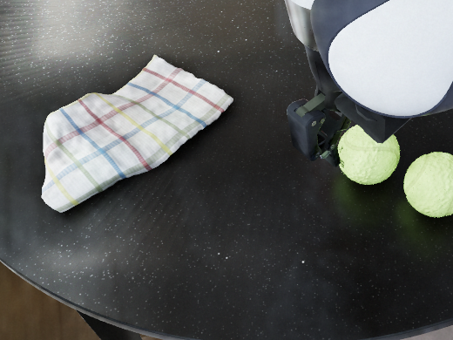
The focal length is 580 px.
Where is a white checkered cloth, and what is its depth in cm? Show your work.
Location: (172, 105)
Opposite edges: (46, 172), (207, 82)
Apparent size = sqrt((207 - 46)^2 + (172 - 82)^2) = 184 px
True size: about 22.7 cm
Depth = focal length * true size / apparent size = 580 * 22.7 / 184 = 71.6 cm
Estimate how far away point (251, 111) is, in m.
0.73
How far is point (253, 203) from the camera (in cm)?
65.4
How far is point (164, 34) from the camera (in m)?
0.83
